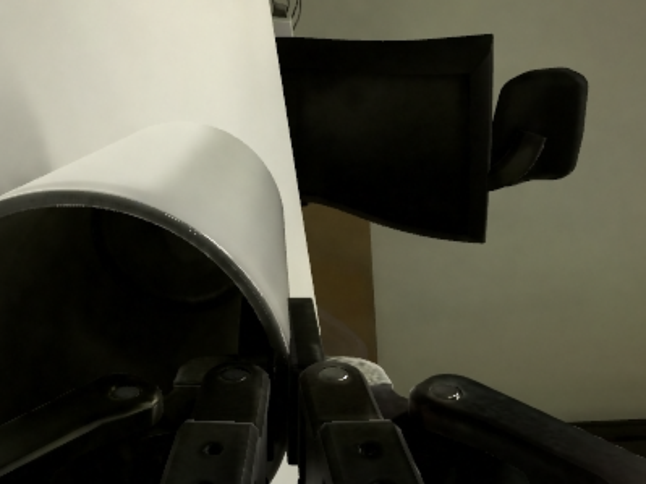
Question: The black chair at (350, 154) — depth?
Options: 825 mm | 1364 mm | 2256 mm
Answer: 1364 mm

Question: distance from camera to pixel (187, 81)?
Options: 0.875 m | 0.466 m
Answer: 0.466 m

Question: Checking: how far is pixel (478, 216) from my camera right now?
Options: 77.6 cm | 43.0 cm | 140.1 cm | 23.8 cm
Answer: 140.1 cm

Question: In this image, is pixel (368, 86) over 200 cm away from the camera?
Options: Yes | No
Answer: No

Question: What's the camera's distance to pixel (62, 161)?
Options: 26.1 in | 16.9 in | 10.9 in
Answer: 10.9 in

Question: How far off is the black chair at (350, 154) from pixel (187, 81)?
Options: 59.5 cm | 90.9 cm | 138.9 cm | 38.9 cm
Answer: 90.9 cm

